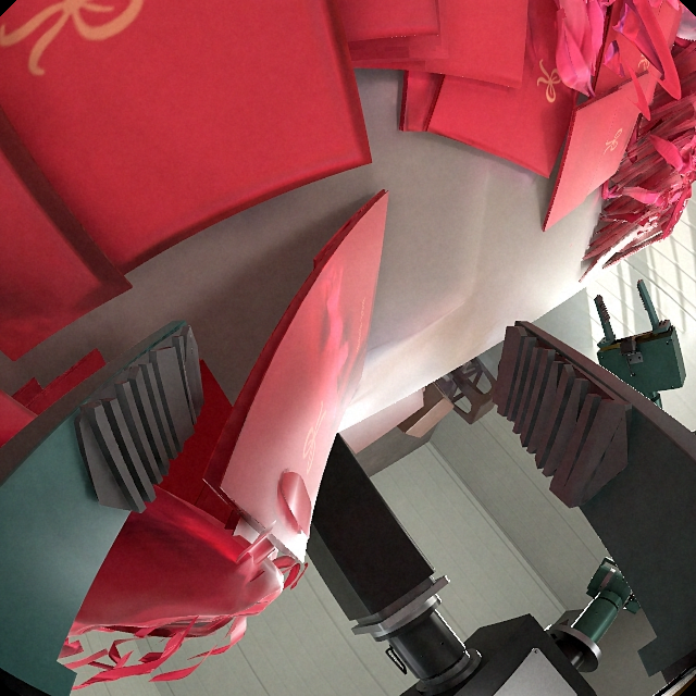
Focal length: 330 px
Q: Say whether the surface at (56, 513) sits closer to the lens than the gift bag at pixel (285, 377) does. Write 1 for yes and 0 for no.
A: 1
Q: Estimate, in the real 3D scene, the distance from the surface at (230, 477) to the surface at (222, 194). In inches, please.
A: 2.5 in
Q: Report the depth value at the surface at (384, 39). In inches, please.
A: 2.5 in
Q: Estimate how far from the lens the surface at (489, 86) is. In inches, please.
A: 4.8 in
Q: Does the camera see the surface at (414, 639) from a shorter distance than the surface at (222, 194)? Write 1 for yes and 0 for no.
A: 0
